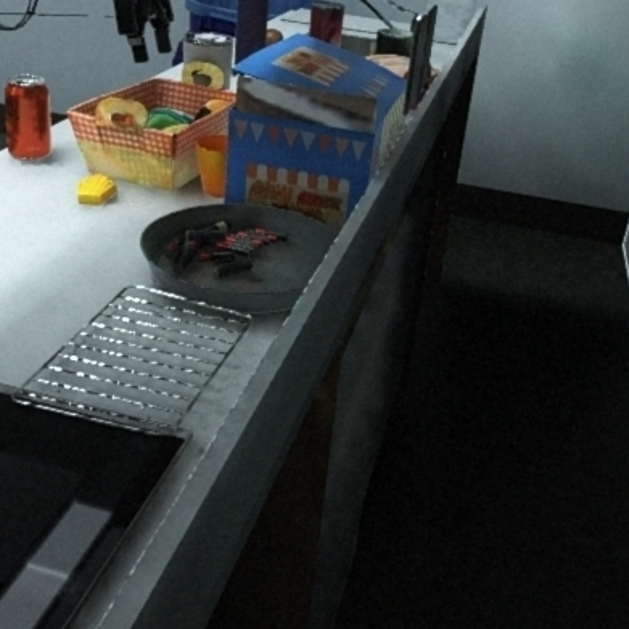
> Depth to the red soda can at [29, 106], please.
approx. 3.9 ft
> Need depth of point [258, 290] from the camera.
approx. 3.1 ft
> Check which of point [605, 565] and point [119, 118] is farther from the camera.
point [605, 565]
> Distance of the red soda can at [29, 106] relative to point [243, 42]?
approx. 2.5 ft
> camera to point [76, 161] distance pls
approx. 4.1 ft
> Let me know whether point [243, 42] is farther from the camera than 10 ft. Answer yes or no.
no
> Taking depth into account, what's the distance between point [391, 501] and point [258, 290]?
approx. 3.7 ft
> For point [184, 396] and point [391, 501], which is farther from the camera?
point [391, 501]
